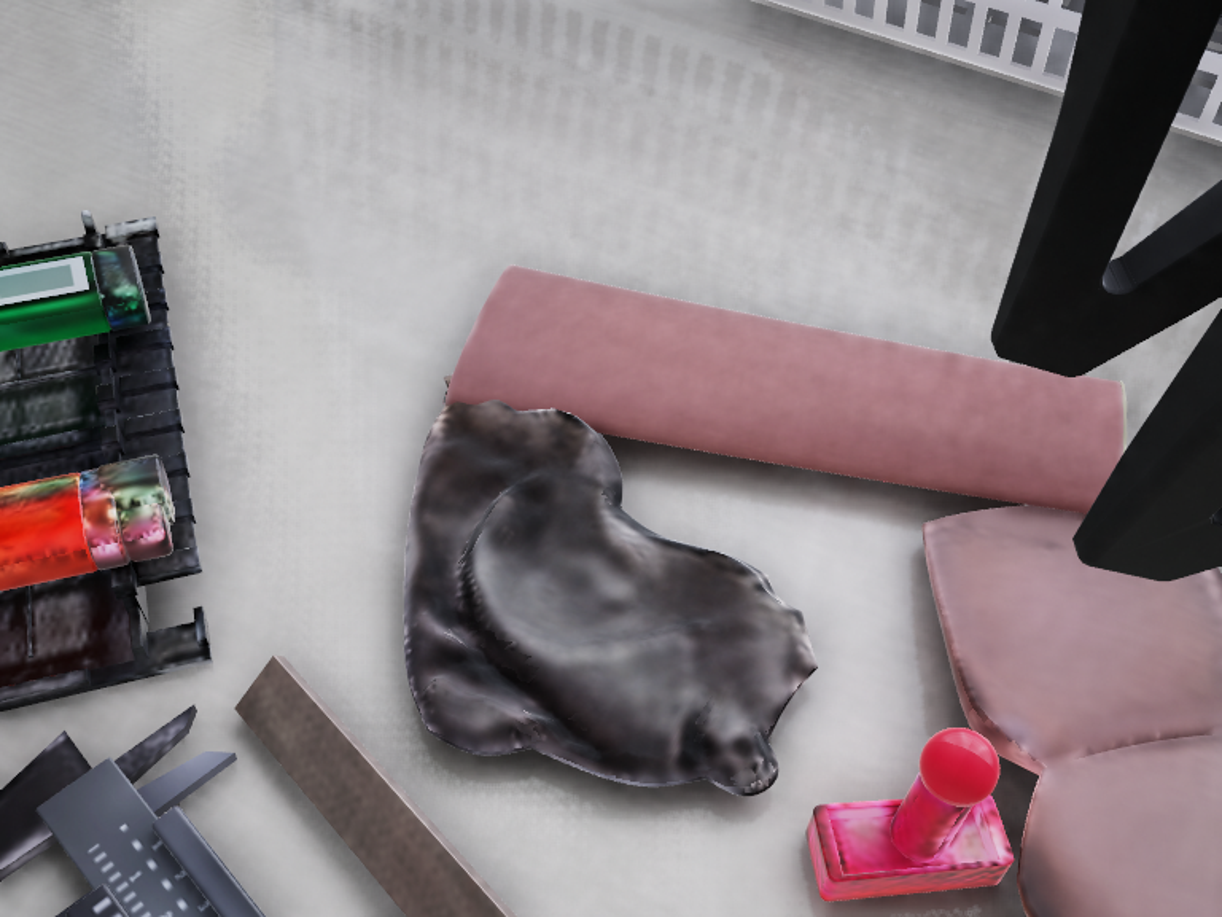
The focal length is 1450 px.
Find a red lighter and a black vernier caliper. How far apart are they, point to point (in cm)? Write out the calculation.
Red lighter: pixel (38, 526), depth ≈ 27.7 cm
Black vernier caliper: pixel (153, 849), depth ≈ 26.5 cm
Offset across the image ≈ 6.4 cm
Depth offset = 27.7 - 26.5 = 1.2 cm
Total distance = √(offset across the image² + depth offset²) = √(6.4² + 1.2²) = 6.5 cm
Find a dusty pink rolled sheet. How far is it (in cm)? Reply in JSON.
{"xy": [635, 374], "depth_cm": 32.5}
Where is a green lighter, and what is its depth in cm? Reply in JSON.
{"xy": [81, 284], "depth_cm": 31.5}
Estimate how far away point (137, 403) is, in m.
0.317
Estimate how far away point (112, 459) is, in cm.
30.6
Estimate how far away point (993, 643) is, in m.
0.281
